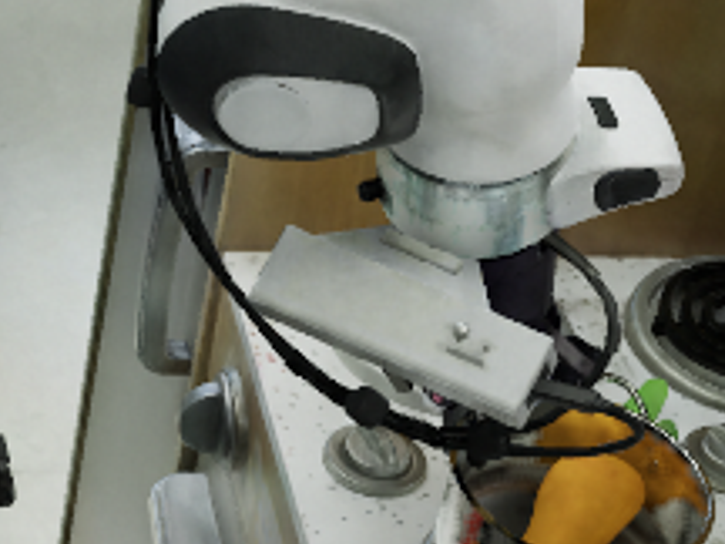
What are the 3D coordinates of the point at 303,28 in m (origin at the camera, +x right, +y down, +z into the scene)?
(-0.024, -0.099, 1.380)

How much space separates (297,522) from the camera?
66.22 inches

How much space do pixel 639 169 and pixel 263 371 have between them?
1.142 feet

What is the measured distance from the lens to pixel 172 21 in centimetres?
140.0

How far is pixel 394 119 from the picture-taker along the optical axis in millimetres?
1403

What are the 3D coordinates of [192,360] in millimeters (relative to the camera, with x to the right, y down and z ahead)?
(-95, 50, 1900)

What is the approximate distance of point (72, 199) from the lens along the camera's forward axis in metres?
2.84

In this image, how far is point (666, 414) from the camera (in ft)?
5.89

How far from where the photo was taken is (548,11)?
1384 mm

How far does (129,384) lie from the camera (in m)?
2.12

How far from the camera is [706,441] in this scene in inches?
69.46

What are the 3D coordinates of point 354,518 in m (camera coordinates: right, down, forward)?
(-0.004, 0.122, 1.682)

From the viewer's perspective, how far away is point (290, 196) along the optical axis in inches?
72.10
